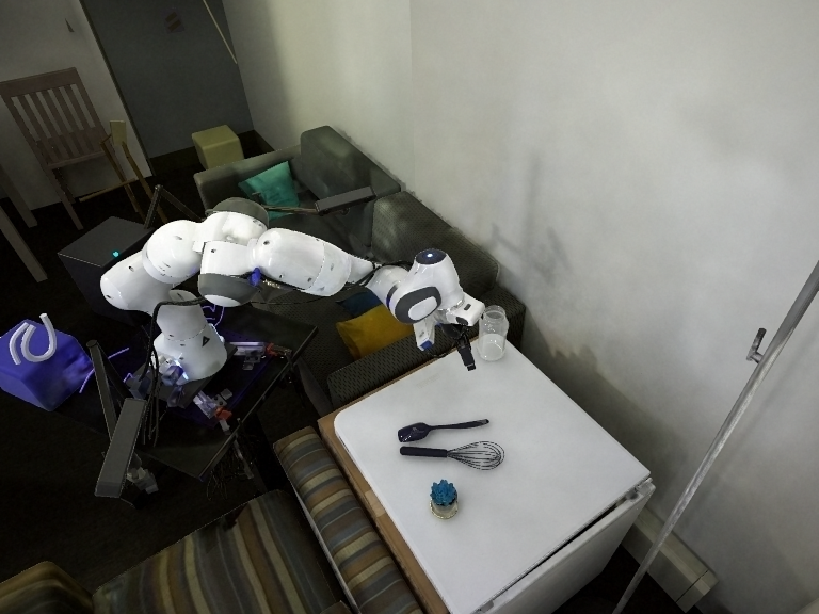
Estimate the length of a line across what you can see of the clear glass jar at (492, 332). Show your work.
True size ≈ 17.5 cm
Edges: (490, 361), (495, 305)
Apparent size = √((495 - 490)² + (361 - 305)²) = 56 px
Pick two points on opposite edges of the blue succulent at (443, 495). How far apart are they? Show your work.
True size ≈ 7.1 cm
Edges: (440, 481), (448, 512)
Apparent size = √((448 - 440)² + (512 - 481)²) = 32 px
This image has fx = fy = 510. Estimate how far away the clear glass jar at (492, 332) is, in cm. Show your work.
Depth = focal length × true size / apparent size = 510 × 17.5 / 56 = 159.4 cm
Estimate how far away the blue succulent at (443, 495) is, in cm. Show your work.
Depth = focal length × true size / apparent size = 510 × 7.1 / 32 = 113.2 cm
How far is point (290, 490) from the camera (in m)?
2.01
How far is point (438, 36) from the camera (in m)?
1.64
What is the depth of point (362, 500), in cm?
133.8
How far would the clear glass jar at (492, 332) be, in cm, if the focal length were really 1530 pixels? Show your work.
Depth = focal length × true size / apparent size = 1530 × 17.5 / 56 = 478.1 cm
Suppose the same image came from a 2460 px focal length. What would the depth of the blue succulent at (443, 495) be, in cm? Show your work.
Depth = focal length × true size / apparent size = 2460 × 7.1 / 32 = 545.8 cm
